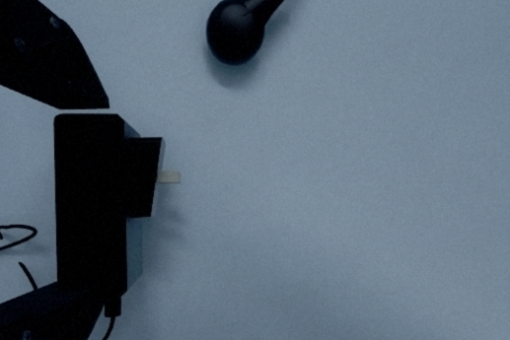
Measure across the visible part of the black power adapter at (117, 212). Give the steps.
True size ≈ 10.3 cm
Edge pixels: (116, 113), (120, 315)
Size in pixels = √((120 - 116)² + (315 - 113)²) = 202 px
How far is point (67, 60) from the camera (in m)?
0.142
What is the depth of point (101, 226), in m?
0.166
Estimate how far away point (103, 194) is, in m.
0.166
